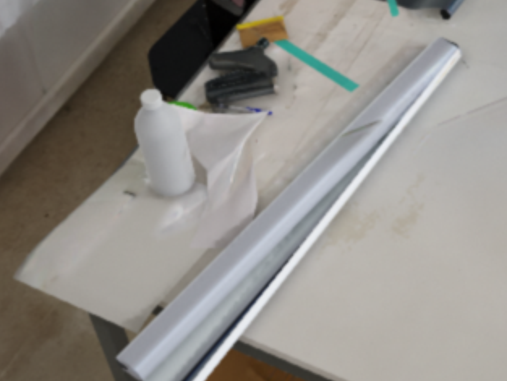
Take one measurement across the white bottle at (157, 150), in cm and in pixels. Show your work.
Real size ≈ 8.5 cm
Edge pixels: (142, 155), (187, 143)
Size in pixels = √((187 − 142)² + (155 − 143)²) = 47 px
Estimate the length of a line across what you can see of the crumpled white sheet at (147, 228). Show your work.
Real size ≈ 51.4 cm
Edge pixels: (74, 305), (261, 112)
Size in pixels = √((261 − 74)² + (305 − 112)²) = 269 px
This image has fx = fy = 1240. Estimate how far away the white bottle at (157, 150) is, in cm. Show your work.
Depth = focal length × real size ÷ size in pixels = 1240 × 8.5 ÷ 47 = 224.3 cm
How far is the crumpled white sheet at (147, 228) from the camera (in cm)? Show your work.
Depth = focal length × real size ÷ size in pixels = 1240 × 51.4 ÷ 269 = 236.9 cm
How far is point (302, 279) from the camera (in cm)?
218.3
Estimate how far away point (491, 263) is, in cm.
215.8
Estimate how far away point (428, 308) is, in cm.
211.1
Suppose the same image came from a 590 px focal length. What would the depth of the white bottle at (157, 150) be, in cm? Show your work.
Depth = focal length × real size ÷ size in pixels = 590 × 8.5 ÷ 47 = 106.7 cm
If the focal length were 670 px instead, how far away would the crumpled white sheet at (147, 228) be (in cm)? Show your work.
Depth = focal length × real size ÷ size in pixels = 670 × 51.4 ÷ 269 = 128.0 cm
